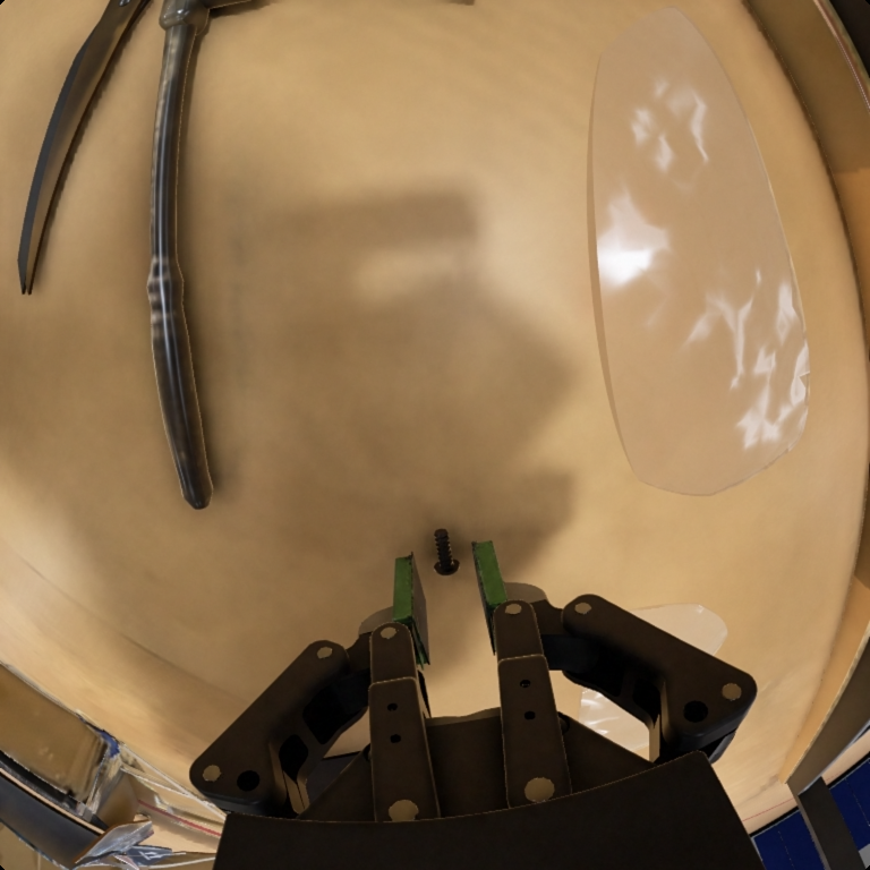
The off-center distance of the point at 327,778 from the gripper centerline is 0.08 m to the left.
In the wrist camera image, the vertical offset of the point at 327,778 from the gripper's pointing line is 0.21 m down.
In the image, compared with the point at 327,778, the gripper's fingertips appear higher.
